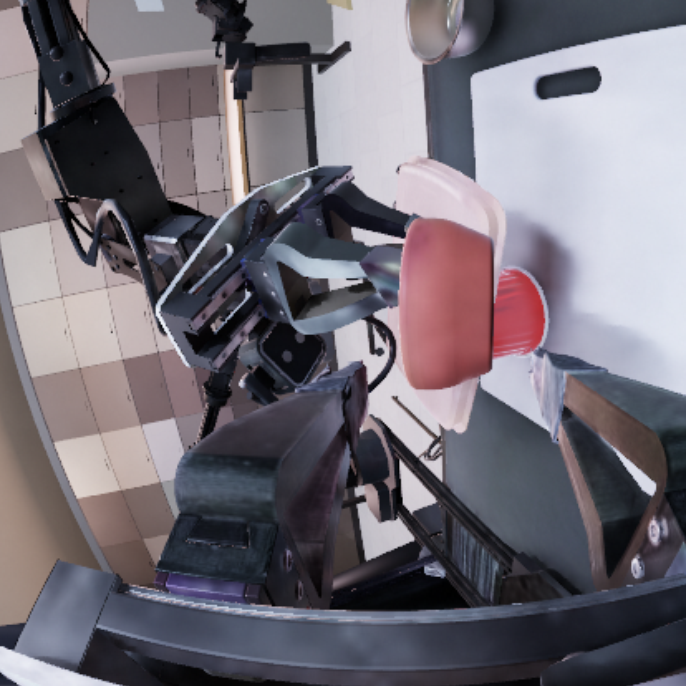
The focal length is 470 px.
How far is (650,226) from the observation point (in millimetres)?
275

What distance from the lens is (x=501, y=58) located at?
1.262 feet

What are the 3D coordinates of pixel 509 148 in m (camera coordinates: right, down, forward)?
(0.155, -0.185, 0.402)

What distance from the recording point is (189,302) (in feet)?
0.672

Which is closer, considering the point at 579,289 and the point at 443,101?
the point at 579,289

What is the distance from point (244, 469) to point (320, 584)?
0.043 metres

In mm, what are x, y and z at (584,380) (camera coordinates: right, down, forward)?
(58, 10, 105)

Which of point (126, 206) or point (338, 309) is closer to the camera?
point (338, 309)

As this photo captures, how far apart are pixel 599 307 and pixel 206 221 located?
302mm

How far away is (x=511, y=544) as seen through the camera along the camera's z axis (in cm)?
56.0

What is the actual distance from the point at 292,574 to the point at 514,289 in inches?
14.89

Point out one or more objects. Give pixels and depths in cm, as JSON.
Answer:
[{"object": "silver metal bowl", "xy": [451, 9], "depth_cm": 42.6}]

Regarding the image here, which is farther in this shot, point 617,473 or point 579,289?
point 579,289

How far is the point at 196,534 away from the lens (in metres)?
0.077

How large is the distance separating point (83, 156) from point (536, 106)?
0.357m

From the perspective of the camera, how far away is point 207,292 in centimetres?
20.7

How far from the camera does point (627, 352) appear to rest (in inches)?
12.66

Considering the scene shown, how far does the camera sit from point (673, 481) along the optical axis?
6.4 cm
